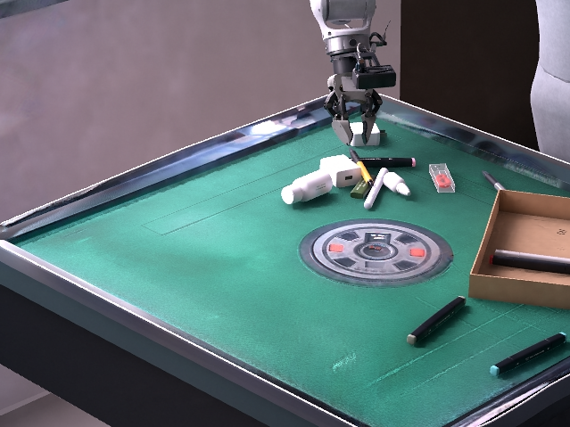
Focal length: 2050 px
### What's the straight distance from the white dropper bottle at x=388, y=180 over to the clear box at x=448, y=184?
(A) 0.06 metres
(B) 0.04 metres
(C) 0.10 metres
(C) 0.10 metres

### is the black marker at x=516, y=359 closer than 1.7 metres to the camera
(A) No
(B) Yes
(A) No

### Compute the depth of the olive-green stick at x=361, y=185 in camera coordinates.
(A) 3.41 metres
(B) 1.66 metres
(A) 3.41 metres

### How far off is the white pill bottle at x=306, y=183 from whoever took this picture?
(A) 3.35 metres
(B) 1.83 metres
(A) 3.35 metres

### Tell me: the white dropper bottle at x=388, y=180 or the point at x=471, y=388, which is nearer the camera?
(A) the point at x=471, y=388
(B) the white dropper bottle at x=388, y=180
(A) the point at x=471, y=388

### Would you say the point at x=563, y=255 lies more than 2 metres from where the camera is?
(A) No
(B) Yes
(B) Yes

